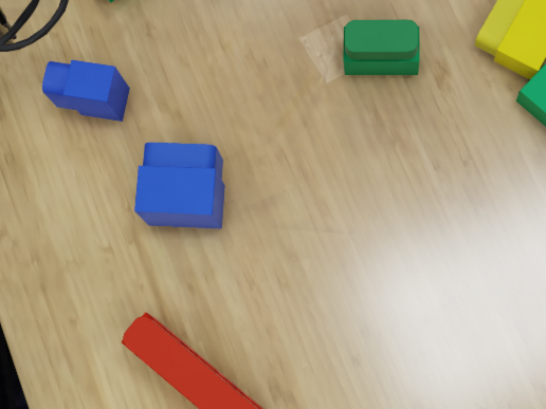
Input: Length of the straight line joining the green block @ (390, 51) and the point at (134, 125)?
Output: 9.2 inches.
Input: I'd like the distance from the camera to the yellow block @ (539, 14).
Output: 40.2 inches.
Input: Tell me if the green block @ (390, 51) is beyond 30 inches from the camera.
Output: Yes.
Input: What is the distance between the yellow block @ (539, 14) and the point at (275, 337), measured point to point?
Output: 13.7 inches.
Input: Depth to the point at (11, 157), please.
Output: 42.1 inches.
Input: Find the depth of the point at (80, 107).
Output: 40.9 inches.
Input: Where along the depth axis is the point at (275, 337), counting from the camera?
Output: 40.1 inches.
Input: Tell me the distance between the camera and the point at (134, 125).
Output: 41.9 inches.
